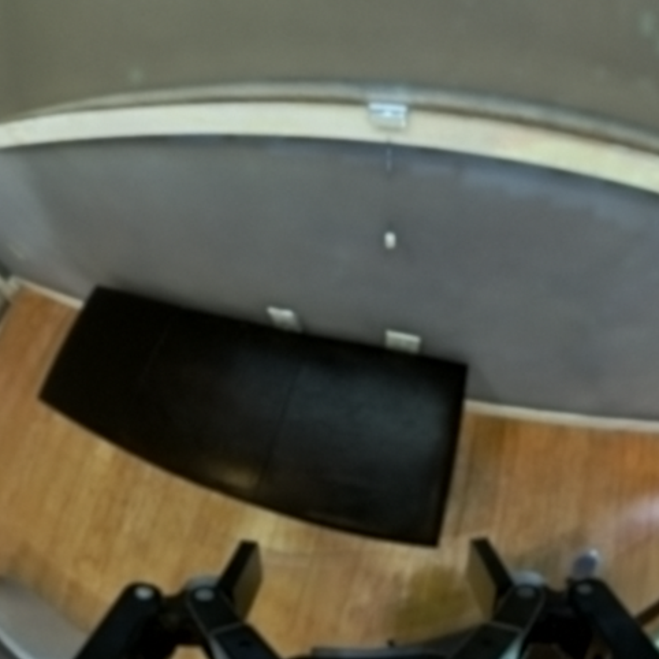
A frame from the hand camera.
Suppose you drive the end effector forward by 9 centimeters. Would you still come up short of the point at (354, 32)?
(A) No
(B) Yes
B
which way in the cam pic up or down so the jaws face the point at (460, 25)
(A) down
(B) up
B
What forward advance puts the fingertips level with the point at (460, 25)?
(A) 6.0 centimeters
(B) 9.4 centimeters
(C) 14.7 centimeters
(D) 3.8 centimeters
C
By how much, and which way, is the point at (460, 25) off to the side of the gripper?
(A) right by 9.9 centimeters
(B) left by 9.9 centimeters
A
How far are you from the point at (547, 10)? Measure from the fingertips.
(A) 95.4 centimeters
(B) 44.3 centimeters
B
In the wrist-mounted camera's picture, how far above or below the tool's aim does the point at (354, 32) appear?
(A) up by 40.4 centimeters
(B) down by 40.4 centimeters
A
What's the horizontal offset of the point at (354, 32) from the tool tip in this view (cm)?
Left by 0.7 centimeters
